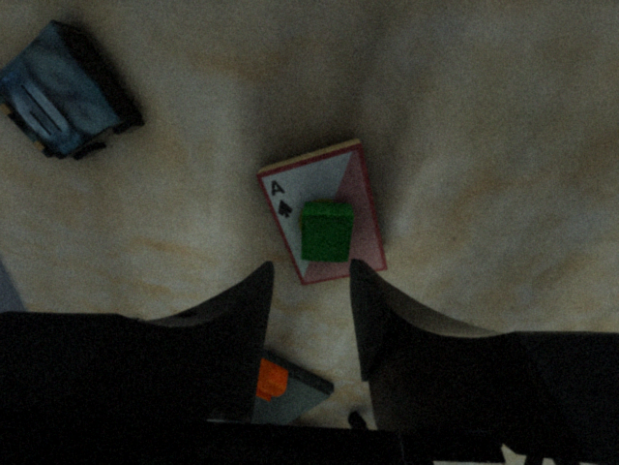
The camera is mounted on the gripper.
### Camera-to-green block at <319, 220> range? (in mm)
about 138 mm

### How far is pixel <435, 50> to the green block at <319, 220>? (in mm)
about 110 mm

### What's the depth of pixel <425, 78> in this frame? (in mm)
about 138 mm

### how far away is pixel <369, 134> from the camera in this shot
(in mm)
about 154 mm

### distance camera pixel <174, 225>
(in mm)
about 195 mm

